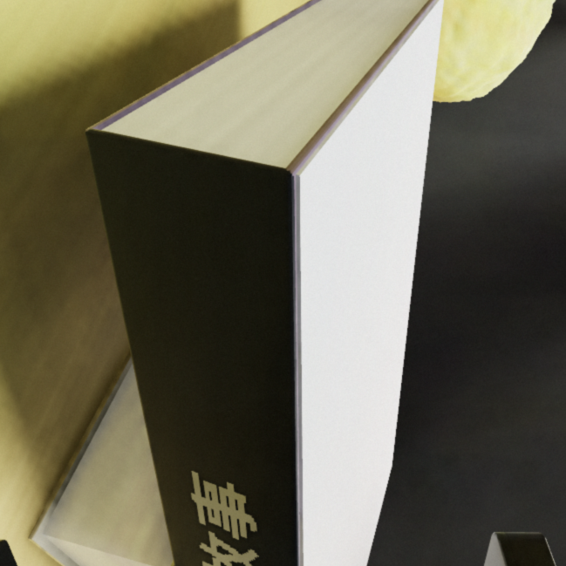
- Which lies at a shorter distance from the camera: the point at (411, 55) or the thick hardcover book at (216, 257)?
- the thick hardcover book at (216, 257)
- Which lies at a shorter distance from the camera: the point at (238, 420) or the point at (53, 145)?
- the point at (238, 420)
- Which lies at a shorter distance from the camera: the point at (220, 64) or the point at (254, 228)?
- the point at (254, 228)
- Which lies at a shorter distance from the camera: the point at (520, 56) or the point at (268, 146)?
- the point at (268, 146)
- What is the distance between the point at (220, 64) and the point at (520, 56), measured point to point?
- around 331 mm
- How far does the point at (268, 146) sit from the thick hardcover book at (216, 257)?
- around 18 mm
